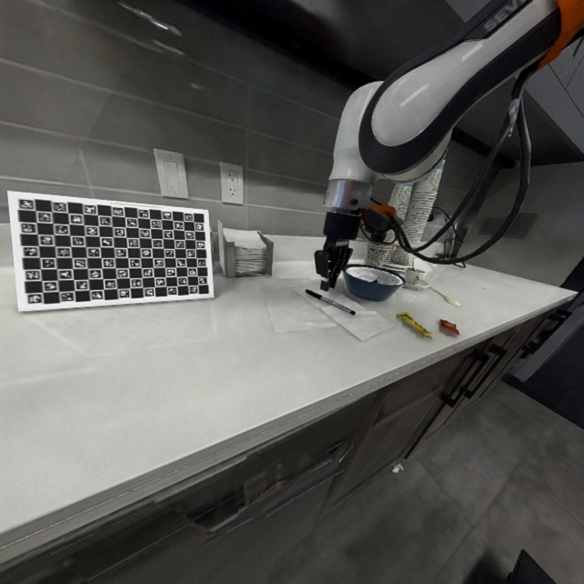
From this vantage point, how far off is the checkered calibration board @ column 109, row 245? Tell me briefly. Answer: Looks like 357 mm.
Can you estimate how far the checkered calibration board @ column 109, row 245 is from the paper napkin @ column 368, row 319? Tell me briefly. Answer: Estimated: 552 mm.
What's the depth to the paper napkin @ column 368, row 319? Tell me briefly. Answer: Approximately 411 mm.
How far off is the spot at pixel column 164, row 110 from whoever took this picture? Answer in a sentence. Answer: The spot at pixel column 164, row 110 sits about 477 mm away.
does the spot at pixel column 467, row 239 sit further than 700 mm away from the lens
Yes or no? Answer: yes
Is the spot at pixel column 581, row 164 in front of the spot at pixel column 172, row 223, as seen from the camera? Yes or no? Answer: no
